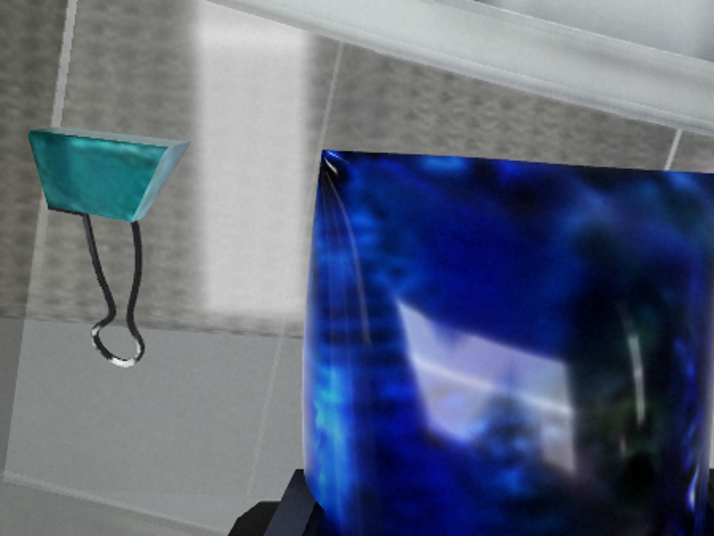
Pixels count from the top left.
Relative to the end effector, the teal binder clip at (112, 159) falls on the left.
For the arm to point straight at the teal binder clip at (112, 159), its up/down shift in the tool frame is 50 mm up.
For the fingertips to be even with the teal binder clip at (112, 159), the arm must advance 60 mm.
